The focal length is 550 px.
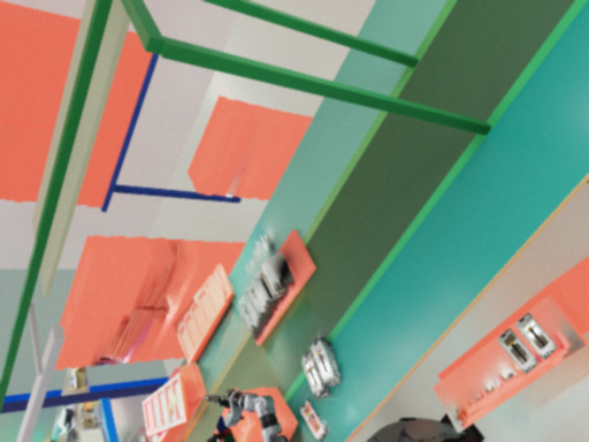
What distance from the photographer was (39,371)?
5.679 ft

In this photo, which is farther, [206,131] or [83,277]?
[83,277]

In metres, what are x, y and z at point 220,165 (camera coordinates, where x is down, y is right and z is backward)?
(-0.315, -0.419, -3.124)

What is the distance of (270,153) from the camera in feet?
10.590

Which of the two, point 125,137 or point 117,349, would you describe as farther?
point 117,349

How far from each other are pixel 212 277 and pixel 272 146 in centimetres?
85.1

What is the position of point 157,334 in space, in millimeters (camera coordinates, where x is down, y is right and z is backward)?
(821, -996, -4008)

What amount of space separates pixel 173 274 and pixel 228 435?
1.563m

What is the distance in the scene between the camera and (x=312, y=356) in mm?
2165

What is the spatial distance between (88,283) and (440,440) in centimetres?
219.3

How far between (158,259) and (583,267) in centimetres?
238.8

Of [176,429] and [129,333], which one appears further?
[129,333]

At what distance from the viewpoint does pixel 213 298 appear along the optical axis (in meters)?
2.852

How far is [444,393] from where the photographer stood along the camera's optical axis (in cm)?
229.7

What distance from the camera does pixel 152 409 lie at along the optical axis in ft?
10.294

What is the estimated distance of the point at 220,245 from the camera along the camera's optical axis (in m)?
3.865

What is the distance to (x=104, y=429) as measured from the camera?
386.2cm
